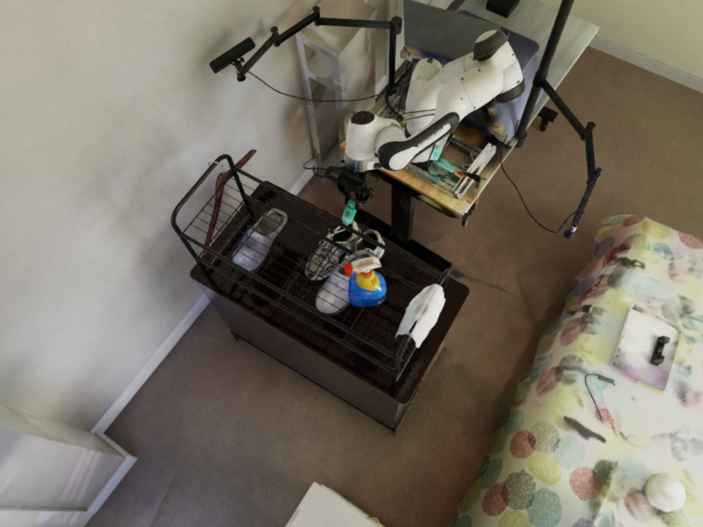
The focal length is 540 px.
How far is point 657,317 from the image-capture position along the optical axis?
2.185 m

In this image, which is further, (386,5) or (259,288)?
(386,5)

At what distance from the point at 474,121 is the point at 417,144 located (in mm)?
783

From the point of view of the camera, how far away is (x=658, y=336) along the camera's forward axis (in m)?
2.151

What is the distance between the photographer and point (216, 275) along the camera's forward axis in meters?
1.991

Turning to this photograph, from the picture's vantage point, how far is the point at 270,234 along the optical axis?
1.818 metres

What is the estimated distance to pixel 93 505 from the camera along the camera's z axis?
2.335 metres

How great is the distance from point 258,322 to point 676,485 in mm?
1563

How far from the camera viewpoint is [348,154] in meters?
1.667

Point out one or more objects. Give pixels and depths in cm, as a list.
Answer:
- black metal shoe rack (441, 281): 151.1 cm
- blue spray bottle (375, 282): 144.9 cm

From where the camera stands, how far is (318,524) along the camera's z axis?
5.684ft

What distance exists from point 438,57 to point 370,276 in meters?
1.158

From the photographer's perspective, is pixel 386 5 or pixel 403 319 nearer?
pixel 403 319

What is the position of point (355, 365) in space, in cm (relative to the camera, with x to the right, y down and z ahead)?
(1.3, 34.5, 183.9)

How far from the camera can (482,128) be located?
2255 mm

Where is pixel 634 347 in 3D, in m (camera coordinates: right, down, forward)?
(1.118, 0.332, 2.137)

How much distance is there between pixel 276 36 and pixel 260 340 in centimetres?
122.6

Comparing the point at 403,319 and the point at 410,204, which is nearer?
the point at 403,319
